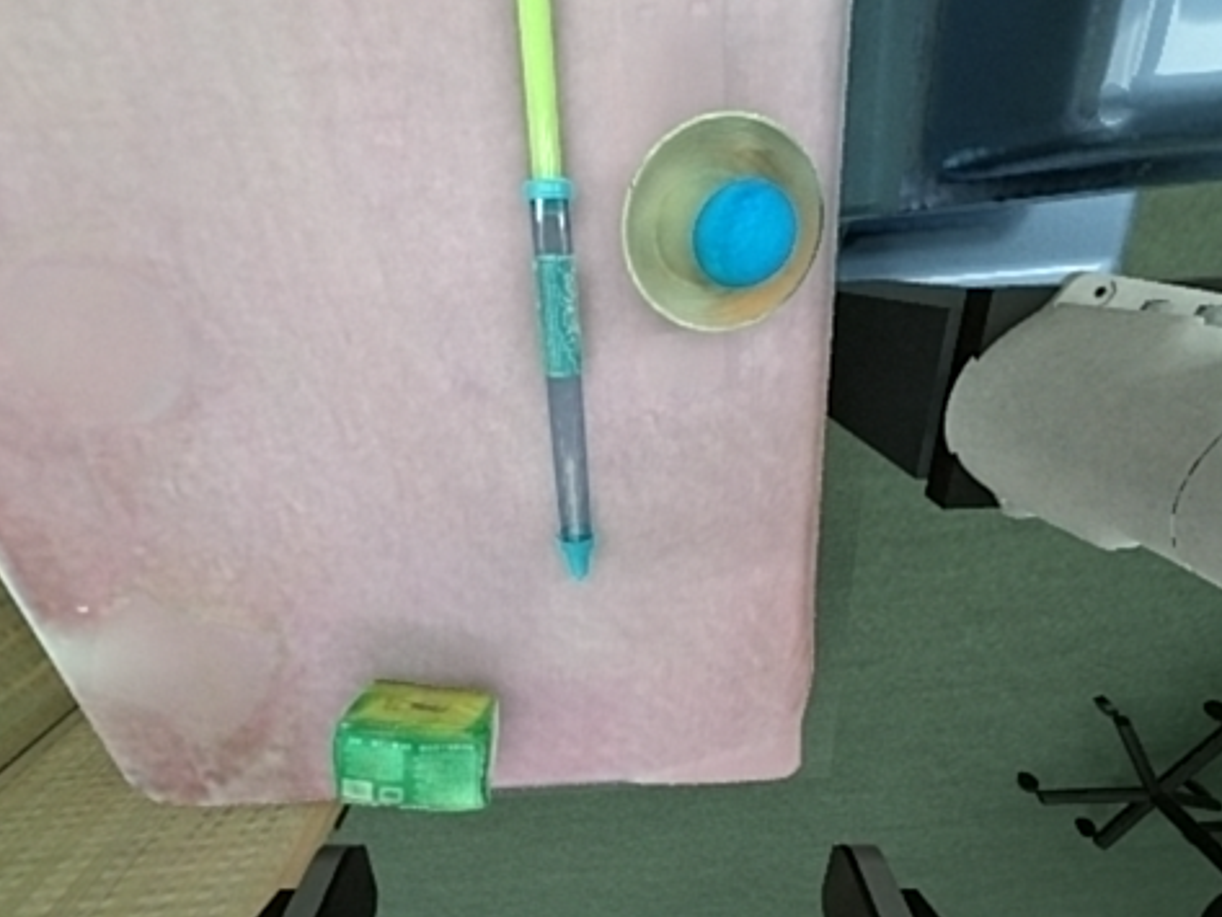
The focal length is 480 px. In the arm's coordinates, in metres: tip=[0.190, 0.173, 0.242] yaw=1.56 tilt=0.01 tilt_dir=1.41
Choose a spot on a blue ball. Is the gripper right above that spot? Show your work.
Blue ball: at (755, 210)
Going straight down, the gripper lands at: (602, 404)
Offset right in the image ≈ 0.086 m
Offset up in the image ≈ 0.132 m
Image right, in the arm's axes = (cos(yaw), sin(yaw)) = (cos(1.56), sin(1.56)) = (0.011, 1.000)
Image up, in the arm's axes = (-sin(yaw), cos(yaw)) = (-1.000, 0.011)
Move = offset right × image right + offset up × image up = 0.086 × (0.011, 1.000) + 0.132 × (-1.000, 0.011) = (-0.131, 0.087) m
Goal = tip + move = (0.190, 0.173) + (-0.131, 0.087) = (0.059, 0.260) m
Distance to move = √((-0.131)² + 0.087²) = 0.157 m
Lined up (within 0.02 m)? 0.157 ≥ 0.02, so no
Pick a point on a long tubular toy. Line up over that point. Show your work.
Long tubular toy: at (569, 383)
Going straight down, the gripper lands at: (602, 404)
Offset right in the image ≈ -0.023 m
Offset up in the image ≈ 0.025 m
Image right, in the arm's axes = (cos(yaw), sin(yaw)) = (cos(1.56), sin(1.56)) = (0.011, 1.000)
Image up, in the arm's axes = (-sin(yaw), cos(yaw)) = (-1.000, 0.011)
Move = offset right × image right + offset up × image up = -0.023 × (0.011, 1.000) + 0.025 × (-1.000, 0.011) = (-0.025, -0.023) m
Goal = tip + move = (0.190, 0.173) + (-0.025, -0.023) = (0.165, 0.150) m
Distance to move = √((-0.025)² + (-0.023)²) = 0.034 m
Already lined up (within 0.02 m)? 0.034 ≥ 0.02, so no
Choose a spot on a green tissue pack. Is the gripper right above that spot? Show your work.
Green tissue pack: at (450, 755)
Going straight down, the gripper lands at: (602, 404)
Offset right in the image ≈ -0.133 m
Offset up in the image ≈ -0.300 m
Image right, in the arm's axes = (cos(yaw), sin(yaw)) = (cos(1.56), sin(1.56)) = (0.011, 1.000)
Image up, in the arm's axes = (-sin(yaw), cos(yaw)) = (-1.000, 0.011)
Move = offset right × image right + offset up × image up = -0.133 × (0.011, 1.000) + (-0.300) × (-1.000, 0.011) = (0.299, -0.136) m
Goal = tip + move = (0.190, 0.173) + (0.299, -0.136) = (0.489, 0.037) m
Distance to move = √(0.299² + (-0.136)²) = 0.328 m
Lined up (within 0.02 m)? 0.328 ≥ 0.02, so no
